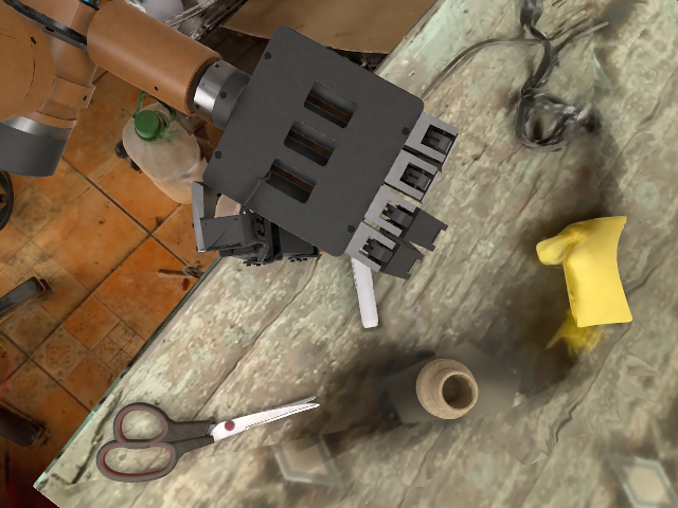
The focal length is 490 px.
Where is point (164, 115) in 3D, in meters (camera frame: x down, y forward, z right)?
(-0.269, 0.955, -0.339)

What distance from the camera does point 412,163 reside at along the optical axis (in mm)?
339

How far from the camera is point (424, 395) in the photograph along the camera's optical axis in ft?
1.52

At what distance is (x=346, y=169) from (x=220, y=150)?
0.303 feet

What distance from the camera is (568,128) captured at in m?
0.54

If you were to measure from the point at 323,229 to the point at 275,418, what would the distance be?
208mm

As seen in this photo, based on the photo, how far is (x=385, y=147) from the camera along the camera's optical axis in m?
0.34

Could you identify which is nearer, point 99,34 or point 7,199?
point 99,34

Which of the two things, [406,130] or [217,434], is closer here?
[406,130]

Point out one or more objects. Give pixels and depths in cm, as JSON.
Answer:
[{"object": "small beige hollow cylinder", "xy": [436, 384], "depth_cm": 44.8}]

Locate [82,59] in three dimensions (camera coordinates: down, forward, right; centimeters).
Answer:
(-14.6, 36.9, -19.3)

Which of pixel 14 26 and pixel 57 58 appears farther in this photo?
pixel 57 58

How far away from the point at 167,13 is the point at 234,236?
2.292 ft

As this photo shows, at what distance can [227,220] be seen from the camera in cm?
34.7

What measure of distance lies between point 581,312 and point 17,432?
3.699 feet

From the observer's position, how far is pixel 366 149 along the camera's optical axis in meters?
0.34

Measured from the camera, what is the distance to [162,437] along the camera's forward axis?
44.0 cm

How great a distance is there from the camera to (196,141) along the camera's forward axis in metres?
1.01
